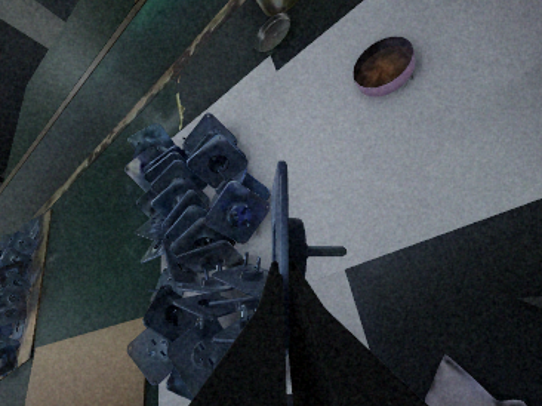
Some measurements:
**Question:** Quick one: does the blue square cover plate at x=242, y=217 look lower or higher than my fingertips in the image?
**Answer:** higher

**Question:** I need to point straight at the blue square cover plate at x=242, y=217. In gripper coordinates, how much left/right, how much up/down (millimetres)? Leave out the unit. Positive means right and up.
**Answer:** -31, -48

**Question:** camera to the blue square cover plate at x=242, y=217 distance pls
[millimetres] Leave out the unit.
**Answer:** 333

